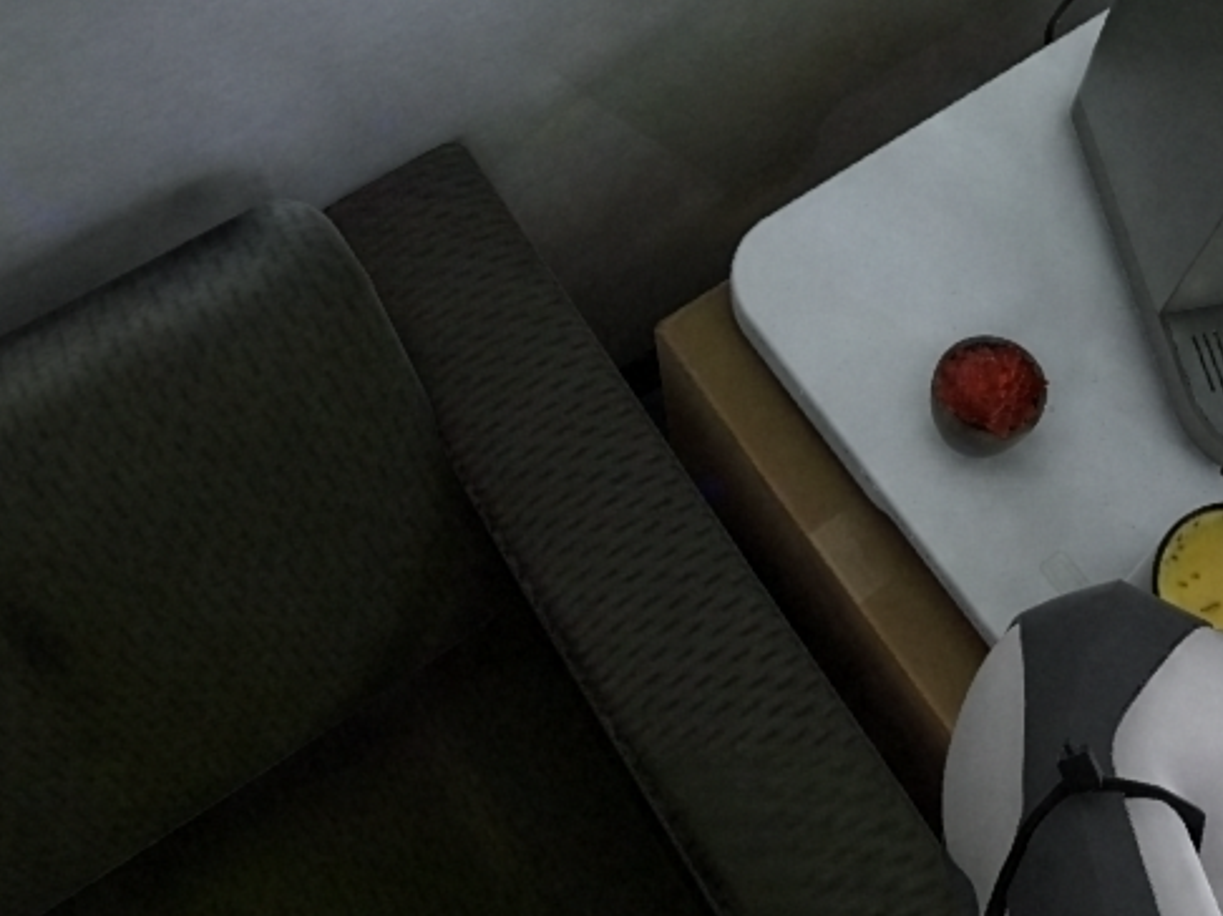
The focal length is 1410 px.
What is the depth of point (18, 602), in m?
0.72
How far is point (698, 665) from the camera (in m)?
0.79
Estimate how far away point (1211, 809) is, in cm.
32.3
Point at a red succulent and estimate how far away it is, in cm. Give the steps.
Location: (987, 371)
Endpoints: (990, 335), (990, 457)
Size in pixels = 457 - 335 = 122 px
Real size ≈ 6.6 cm
Depth = focal length * real size / size in pixels = 1410 * 6.6 / 122 = 76.3 cm
